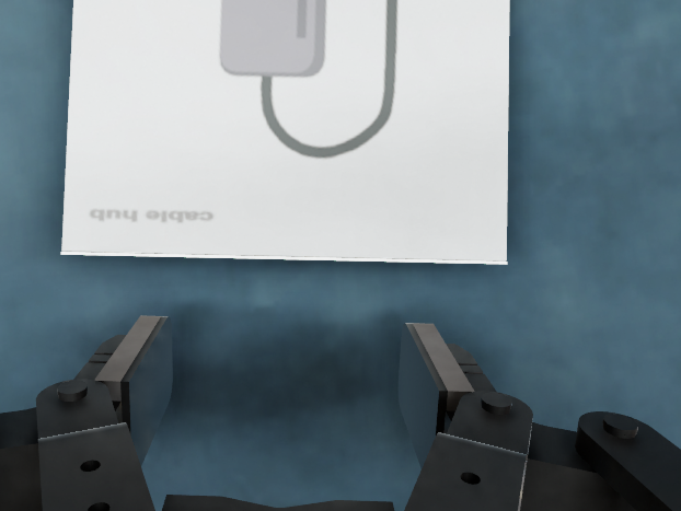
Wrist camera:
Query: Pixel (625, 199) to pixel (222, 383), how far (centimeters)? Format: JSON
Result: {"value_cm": 12.1}
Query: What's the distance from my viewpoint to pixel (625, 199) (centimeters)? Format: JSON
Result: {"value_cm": 17.6}
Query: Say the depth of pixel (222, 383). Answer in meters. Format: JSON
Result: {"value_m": 0.166}
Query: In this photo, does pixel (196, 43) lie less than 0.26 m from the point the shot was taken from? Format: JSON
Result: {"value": true}
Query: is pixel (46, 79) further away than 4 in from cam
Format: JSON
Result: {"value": true}
